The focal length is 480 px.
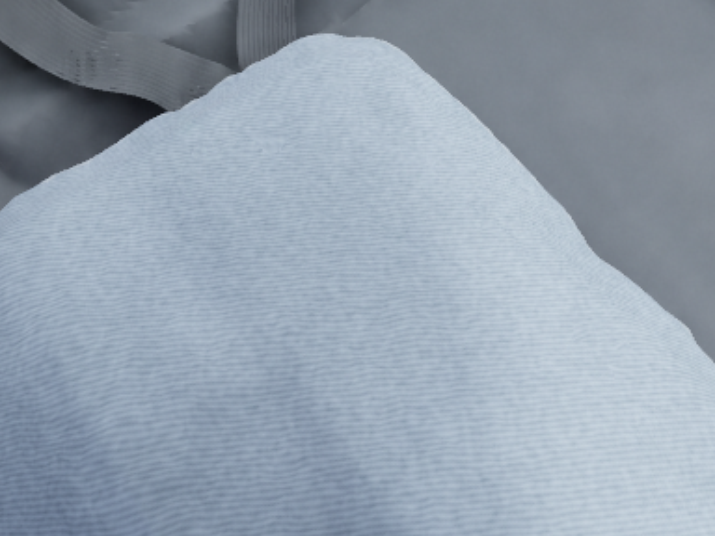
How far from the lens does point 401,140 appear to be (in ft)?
0.40

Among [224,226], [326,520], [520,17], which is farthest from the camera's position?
[520,17]

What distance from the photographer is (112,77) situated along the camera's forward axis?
0.18m

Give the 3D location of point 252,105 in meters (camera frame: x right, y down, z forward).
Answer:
(-0.024, -0.038, 0.134)

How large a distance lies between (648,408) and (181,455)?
9.1 cm

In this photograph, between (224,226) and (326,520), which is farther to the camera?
(224,226)

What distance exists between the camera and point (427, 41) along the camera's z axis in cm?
20.7

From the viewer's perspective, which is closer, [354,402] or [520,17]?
[354,402]

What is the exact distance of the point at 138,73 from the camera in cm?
18.2

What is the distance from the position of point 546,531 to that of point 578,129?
0.507 ft

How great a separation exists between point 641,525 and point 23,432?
0.396ft

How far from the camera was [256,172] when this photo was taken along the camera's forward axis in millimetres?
122

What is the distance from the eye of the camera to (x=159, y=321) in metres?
0.10

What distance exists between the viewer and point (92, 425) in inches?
3.77

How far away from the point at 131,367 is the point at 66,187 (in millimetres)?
56

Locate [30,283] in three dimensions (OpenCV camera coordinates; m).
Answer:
(-0.068, 0.006, 0.115)

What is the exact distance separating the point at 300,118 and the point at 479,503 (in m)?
0.10

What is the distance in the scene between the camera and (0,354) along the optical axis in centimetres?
11.1

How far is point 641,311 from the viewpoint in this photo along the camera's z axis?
9.9 centimetres

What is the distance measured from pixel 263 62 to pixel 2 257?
8.1 cm

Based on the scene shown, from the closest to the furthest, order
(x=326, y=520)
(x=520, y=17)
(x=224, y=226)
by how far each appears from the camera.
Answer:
(x=326, y=520) < (x=224, y=226) < (x=520, y=17)

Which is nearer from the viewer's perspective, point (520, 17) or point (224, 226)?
point (224, 226)

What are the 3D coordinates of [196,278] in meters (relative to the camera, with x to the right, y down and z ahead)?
(-0.033, 0.004, 0.109)
